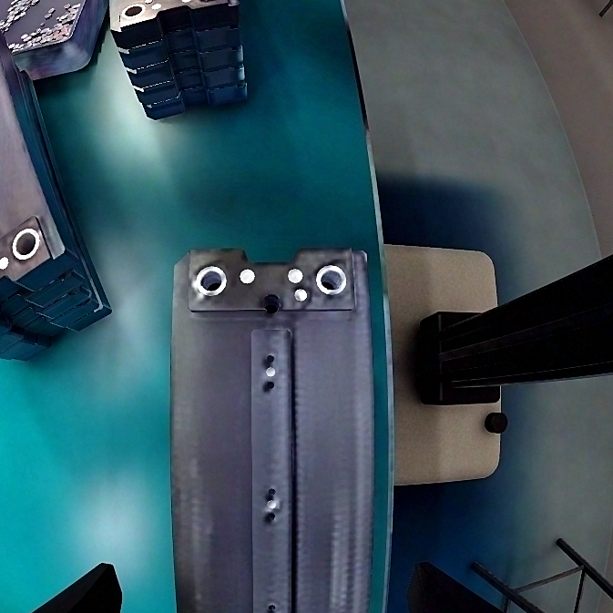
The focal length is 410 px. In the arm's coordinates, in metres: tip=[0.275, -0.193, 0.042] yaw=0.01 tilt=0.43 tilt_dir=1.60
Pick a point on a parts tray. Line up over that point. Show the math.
Parts tray: at (79, 52)
Going straight down, the gripper lands at: (265, 578)
Offset right in the image ≈ -0.107 m
Offset up in the image ≈ 0.236 m
Image right, in the arm's axes = (cos(yaw), sin(yaw)) = (cos(0.01), sin(0.01)) = (1.000, 0.010)
Image up, in the arm's axes = (-sin(yaw), cos(yaw)) = (-0.010, 1.000)
Move = offset right * image right + offset up * image up = -0.107 * (1.000, 0.010) + 0.236 * (-0.010, 1.000) = (-0.109, 0.235) m
Target = tip + move = (0.275, -0.193) + (-0.109, 0.235) = (0.166, 0.042) m
Distance to move = sqrt((-0.109)^2 + 0.235^2) = 0.259 m
Lined up before moving (within 0.02 m)? 0.259 >= 0.02, so no
